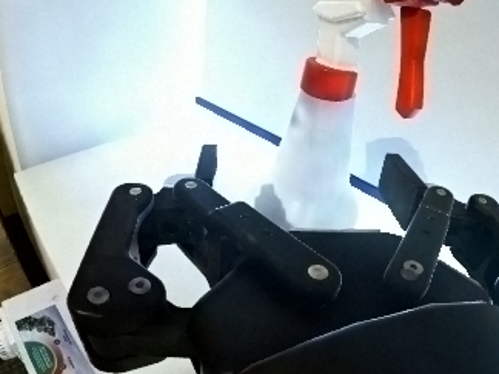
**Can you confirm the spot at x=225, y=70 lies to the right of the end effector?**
no

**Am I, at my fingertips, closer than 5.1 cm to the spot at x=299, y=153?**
yes

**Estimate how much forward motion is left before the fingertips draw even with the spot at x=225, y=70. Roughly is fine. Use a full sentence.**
The approach-axis offset between the TCP and the spot at x=225, y=70 is 43 cm.

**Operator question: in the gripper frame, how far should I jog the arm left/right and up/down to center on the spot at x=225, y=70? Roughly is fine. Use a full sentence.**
In the tool frame, pointing the fingers straight at the spot at x=225, y=70 calls for a shift of 6 cm to the left and 5 cm down.

